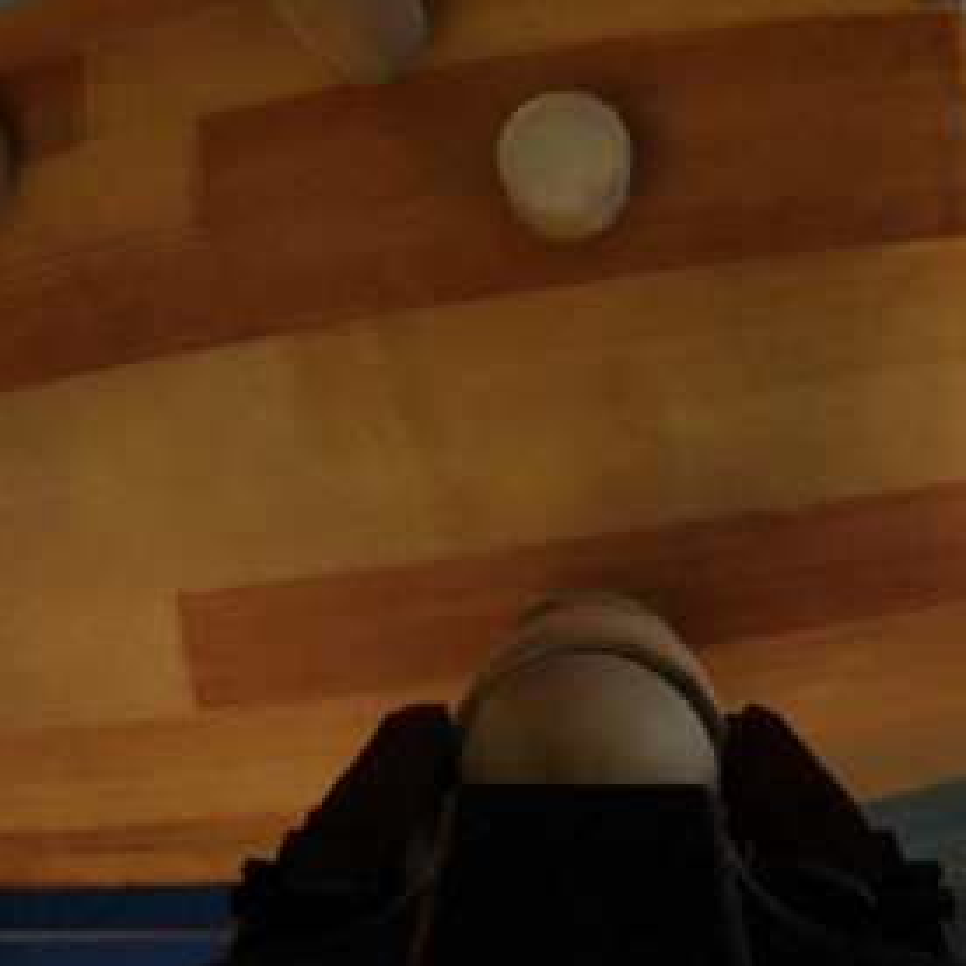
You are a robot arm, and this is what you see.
> How far should the jaws open to grab the short wooden cylinder at [565, 183]?
1: 1.5 centimeters 2: 2.8 centimeters 3: 9.7 centimeters 4: 5.2 centimeters
2: 2.8 centimeters
> Depth of the short wooden cylinder at [565, 183] from the viewer?
1: 21.2 centimeters 2: 40.9 centimeters
1: 21.2 centimeters
